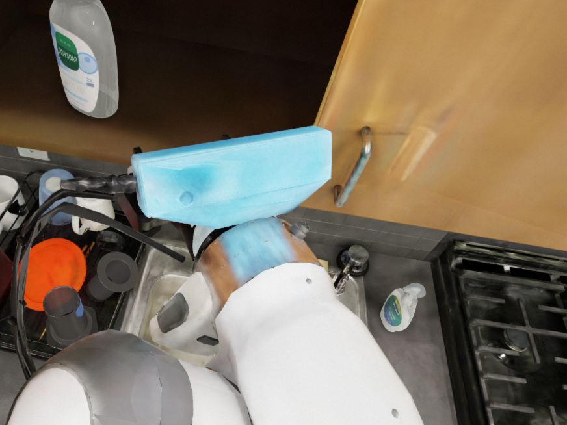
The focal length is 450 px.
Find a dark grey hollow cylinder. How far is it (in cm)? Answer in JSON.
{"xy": [64, 301], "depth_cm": 88.3}
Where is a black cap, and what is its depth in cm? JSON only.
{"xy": [106, 237], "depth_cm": 98.9}
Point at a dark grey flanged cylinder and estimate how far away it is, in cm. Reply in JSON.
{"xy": [118, 268], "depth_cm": 92.6}
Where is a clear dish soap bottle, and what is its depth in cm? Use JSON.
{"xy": [78, 69], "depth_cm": 54.8}
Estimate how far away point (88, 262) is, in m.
1.045
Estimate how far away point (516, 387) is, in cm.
96.0
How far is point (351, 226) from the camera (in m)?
1.103
